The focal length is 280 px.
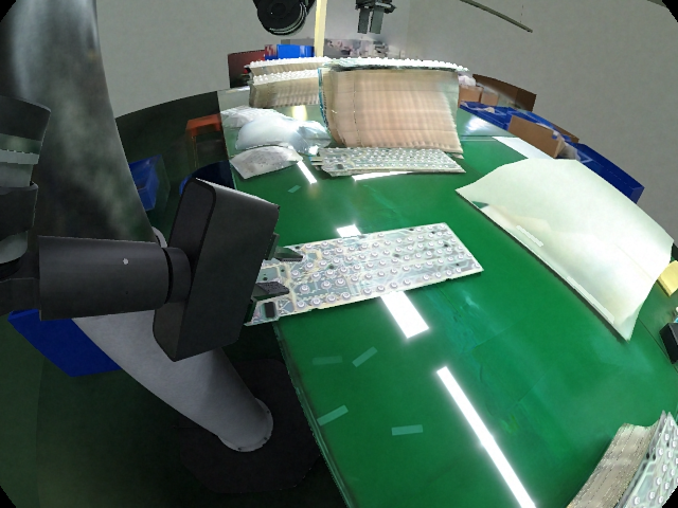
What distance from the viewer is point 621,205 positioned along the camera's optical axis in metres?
0.503

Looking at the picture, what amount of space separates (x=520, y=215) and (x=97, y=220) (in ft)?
2.181

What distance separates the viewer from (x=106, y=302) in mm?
122

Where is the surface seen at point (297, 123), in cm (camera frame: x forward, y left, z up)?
(73.6, 11.8, 36.9)

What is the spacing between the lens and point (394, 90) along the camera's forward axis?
1.978 ft

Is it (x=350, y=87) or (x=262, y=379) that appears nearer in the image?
(x=350, y=87)

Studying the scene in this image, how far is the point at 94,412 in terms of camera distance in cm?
75.1

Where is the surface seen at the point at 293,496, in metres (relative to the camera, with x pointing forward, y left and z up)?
(0.677, 0.147, -0.794)

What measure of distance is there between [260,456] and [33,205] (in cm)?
97.5

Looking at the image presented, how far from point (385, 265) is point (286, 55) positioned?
4.742 feet

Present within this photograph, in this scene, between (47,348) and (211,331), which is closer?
(211,331)

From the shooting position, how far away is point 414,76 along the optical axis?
592 millimetres

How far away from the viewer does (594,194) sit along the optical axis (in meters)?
0.516

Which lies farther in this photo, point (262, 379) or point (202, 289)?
point (262, 379)

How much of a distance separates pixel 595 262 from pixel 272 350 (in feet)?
3.626

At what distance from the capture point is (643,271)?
321mm

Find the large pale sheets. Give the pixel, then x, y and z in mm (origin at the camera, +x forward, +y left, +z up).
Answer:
(594, 248), at (383, -487, 11)

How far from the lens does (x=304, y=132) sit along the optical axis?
27.22 inches
